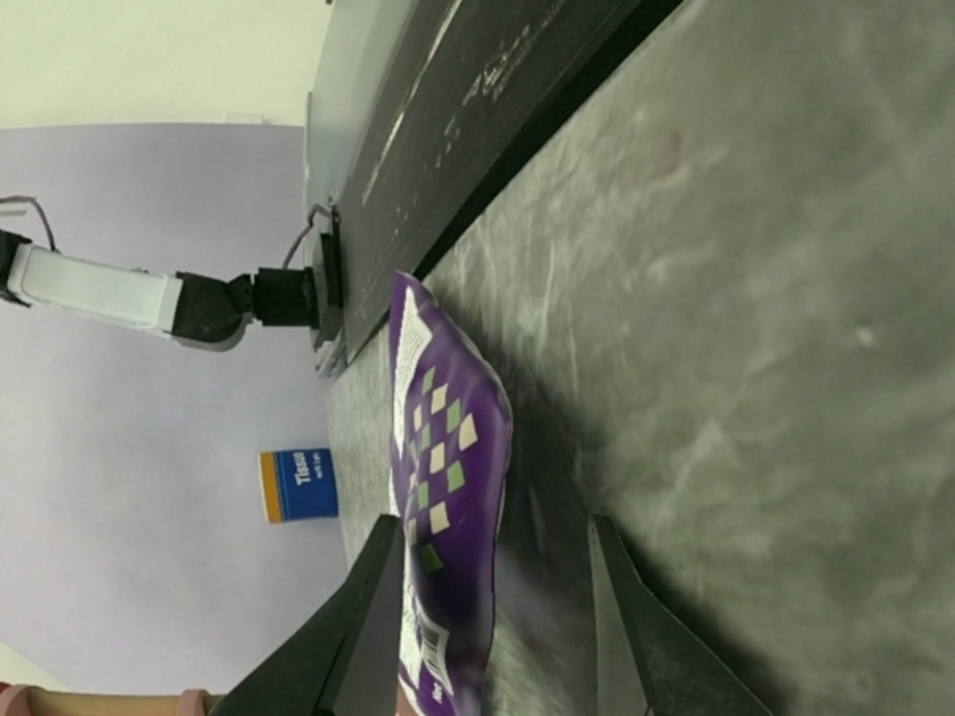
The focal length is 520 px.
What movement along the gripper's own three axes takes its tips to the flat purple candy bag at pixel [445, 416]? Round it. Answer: The fingertips need to go 1 cm to the left, 4 cm up and 1 cm forward.
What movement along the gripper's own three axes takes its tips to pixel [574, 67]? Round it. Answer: The fingertips need to go 3 cm to the right, 14 cm up and 8 cm forward.
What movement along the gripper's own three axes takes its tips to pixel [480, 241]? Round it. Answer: The fingertips need to go 1 cm to the left, 7 cm up and 9 cm forward.
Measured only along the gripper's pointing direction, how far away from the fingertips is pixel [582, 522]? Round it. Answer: Close to 1 cm.
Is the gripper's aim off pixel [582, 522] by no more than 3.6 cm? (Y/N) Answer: Y.
